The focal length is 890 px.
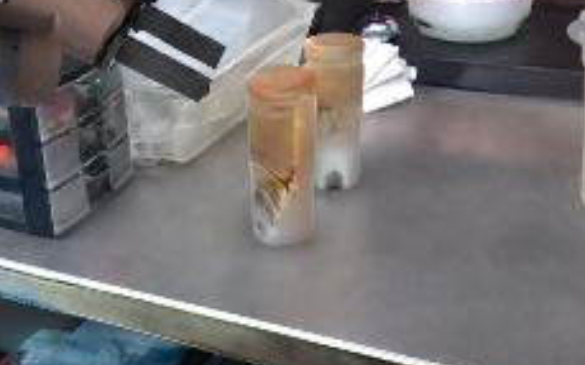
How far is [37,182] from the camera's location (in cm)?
88.1

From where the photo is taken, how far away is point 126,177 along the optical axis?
3.326ft

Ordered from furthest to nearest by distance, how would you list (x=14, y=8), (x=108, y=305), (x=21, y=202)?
(x=21, y=202) → (x=108, y=305) → (x=14, y=8)

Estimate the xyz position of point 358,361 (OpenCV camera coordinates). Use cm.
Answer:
(5.3, 14.5, 75.0)

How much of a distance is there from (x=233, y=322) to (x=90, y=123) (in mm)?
285

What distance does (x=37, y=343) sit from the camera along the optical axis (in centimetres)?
117.3

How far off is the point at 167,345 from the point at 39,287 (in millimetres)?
305

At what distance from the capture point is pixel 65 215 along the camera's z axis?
90.9 centimetres

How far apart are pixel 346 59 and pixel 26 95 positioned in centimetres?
40.6

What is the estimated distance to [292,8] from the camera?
1210 millimetres

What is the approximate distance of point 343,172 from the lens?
38.72 inches

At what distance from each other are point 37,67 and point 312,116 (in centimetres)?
31.5

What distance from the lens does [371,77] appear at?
1190 millimetres

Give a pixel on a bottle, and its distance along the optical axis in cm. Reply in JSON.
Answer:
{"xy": [292, 154], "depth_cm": 84.2}

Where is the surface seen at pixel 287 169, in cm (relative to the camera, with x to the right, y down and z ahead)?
(-0.5, -1.2, 84.8)

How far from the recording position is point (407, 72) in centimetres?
121.9

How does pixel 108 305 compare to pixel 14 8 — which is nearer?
pixel 14 8

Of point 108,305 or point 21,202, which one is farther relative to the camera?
point 21,202
